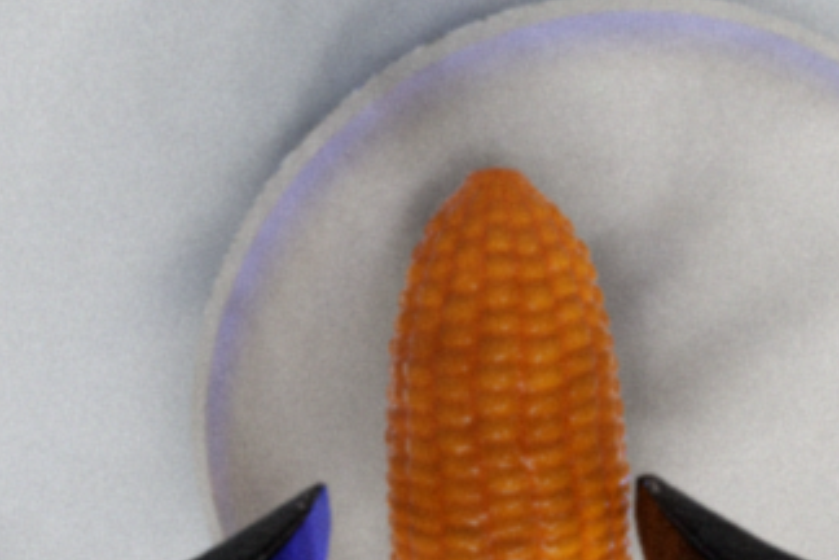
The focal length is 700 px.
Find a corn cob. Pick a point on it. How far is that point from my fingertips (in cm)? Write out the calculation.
Where the fingertips would meet: at (483, 512), depth: about 13.0 cm
Corn cob: at (498, 343), depth: about 11.7 cm
Forward = object depth - fingertip depth = 11.7 - 13.0 = -1.3 cm
Right of the fingertips: about 0.3 cm
Down from the fingertips: about -3.5 cm
Distance = sqrt(forward^2 + right^2 + down^2) = sqrt((-1.3)^2 + 0.3^2 + (-3.5)^2) = 3.7 cm
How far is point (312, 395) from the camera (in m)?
0.16
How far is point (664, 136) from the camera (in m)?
0.15
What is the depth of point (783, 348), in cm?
15.8
